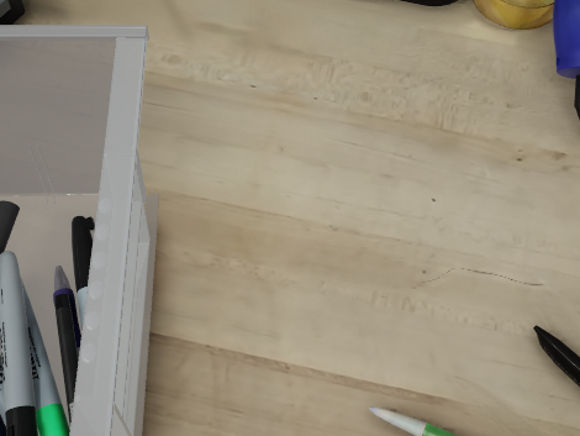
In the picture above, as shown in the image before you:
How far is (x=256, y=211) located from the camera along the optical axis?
43.6cm

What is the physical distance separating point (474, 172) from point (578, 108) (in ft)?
0.257

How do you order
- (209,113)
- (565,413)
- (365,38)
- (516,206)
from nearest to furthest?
(565,413)
(516,206)
(209,113)
(365,38)

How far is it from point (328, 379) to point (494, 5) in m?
0.310

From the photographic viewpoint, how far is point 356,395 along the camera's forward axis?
0.376 metres

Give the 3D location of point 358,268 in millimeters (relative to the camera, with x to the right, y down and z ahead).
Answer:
(40, 30, 417)

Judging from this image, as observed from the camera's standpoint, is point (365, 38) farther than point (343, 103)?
Yes

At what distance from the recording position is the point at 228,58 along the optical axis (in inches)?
19.84

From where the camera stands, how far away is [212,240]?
424mm

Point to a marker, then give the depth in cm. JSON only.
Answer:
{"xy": [20, 388], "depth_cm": 34.4}

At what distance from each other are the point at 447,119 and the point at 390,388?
19.5 cm

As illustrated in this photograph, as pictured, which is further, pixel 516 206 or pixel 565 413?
pixel 516 206

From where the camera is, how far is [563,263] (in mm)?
424

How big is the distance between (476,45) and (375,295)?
0.730 ft

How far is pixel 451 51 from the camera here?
516 millimetres

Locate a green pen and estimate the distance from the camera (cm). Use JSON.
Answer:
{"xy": [423, 434], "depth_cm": 35.9}

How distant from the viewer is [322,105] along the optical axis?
48.4cm

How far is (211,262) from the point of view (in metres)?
0.416

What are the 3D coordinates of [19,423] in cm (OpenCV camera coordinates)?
(-12.7, 9.6, 33.5)
